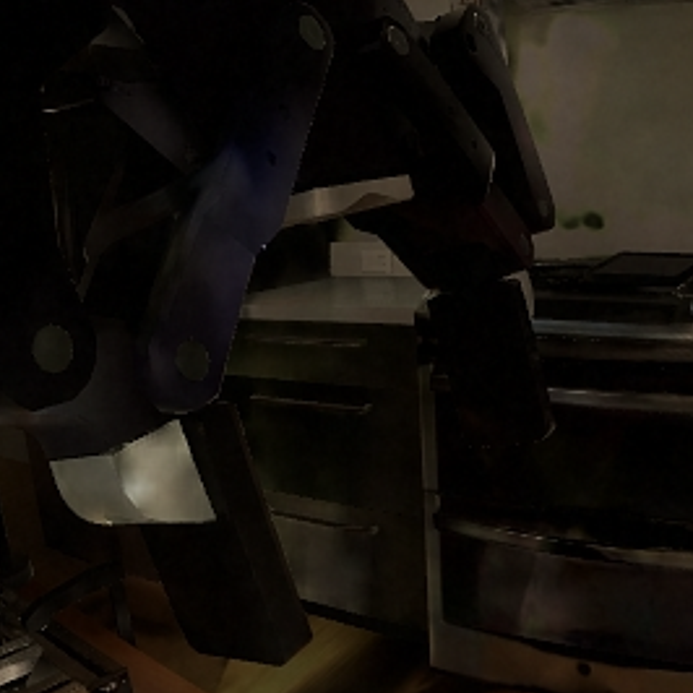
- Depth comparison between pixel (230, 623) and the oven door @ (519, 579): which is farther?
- the oven door @ (519, 579)
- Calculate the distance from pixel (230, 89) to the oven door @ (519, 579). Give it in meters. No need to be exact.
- approximately 1.57 meters
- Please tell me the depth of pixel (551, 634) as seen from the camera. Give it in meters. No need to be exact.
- approximately 1.53 meters
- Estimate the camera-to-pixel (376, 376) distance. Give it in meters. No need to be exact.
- approximately 1.77 meters
